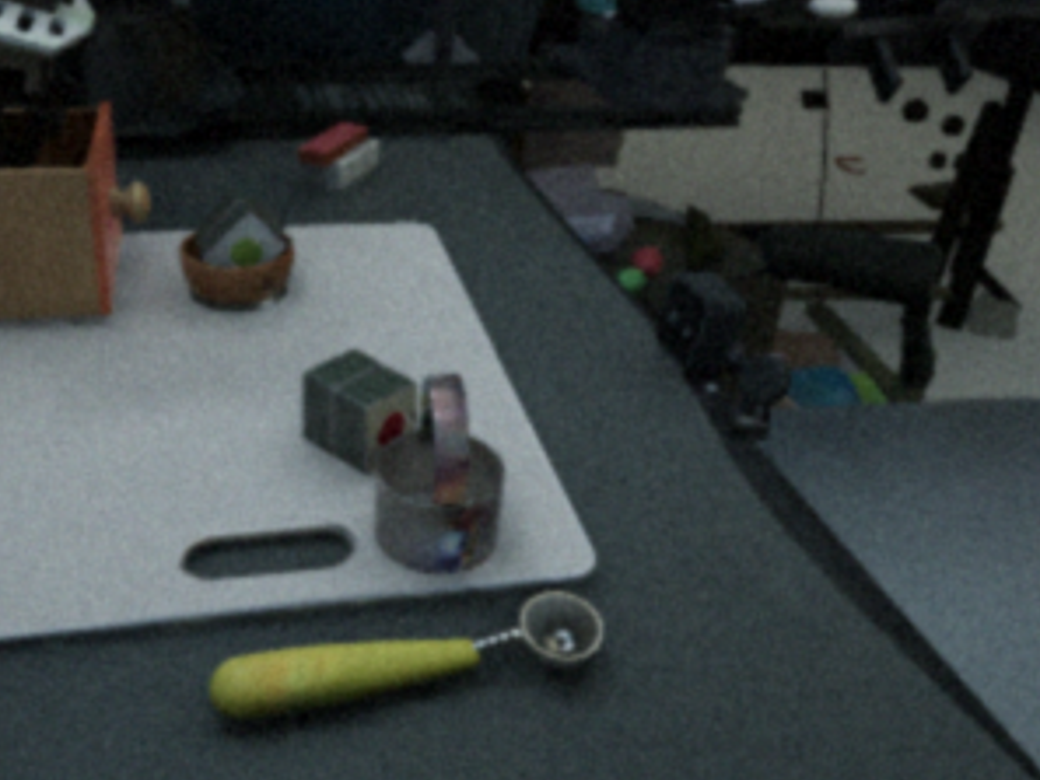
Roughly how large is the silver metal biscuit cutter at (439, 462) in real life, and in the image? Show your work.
True size: about 8.2 cm
Edges: (439, 374), (439, 573)
Apparent size = 573 - 374 = 199 px
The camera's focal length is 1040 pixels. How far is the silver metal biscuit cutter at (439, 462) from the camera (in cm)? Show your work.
Depth = focal length * true size / apparent size = 1040 * 8.2 / 199 = 42.9 cm
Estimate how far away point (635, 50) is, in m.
0.983
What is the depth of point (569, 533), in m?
0.451
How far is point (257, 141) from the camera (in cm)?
89.5
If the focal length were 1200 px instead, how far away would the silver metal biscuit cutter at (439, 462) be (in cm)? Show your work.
Depth = focal length * true size / apparent size = 1200 * 8.2 / 199 = 49.4 cm
